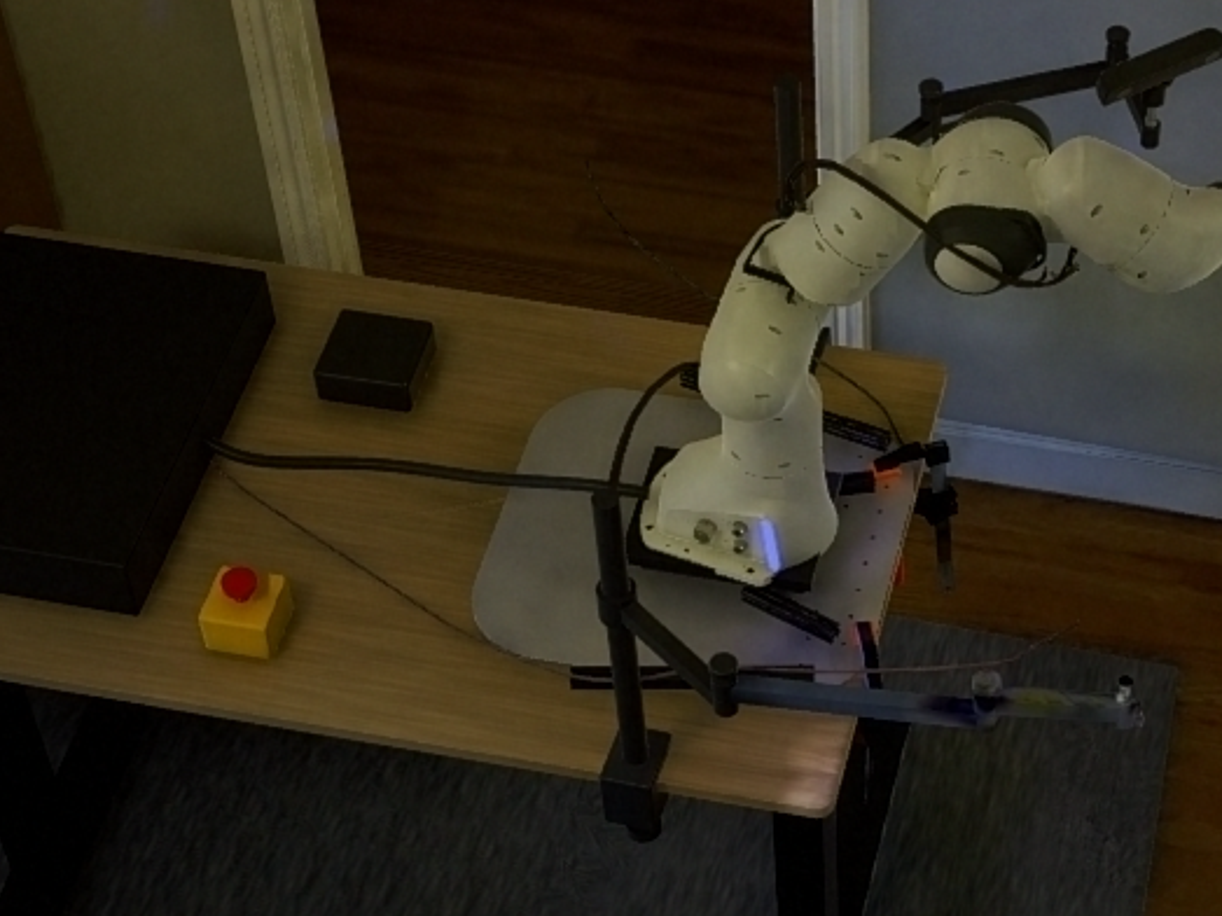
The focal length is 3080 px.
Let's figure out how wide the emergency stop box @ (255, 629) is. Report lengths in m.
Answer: 0.09 metres
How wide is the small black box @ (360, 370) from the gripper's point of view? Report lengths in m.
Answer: 0.13 metres
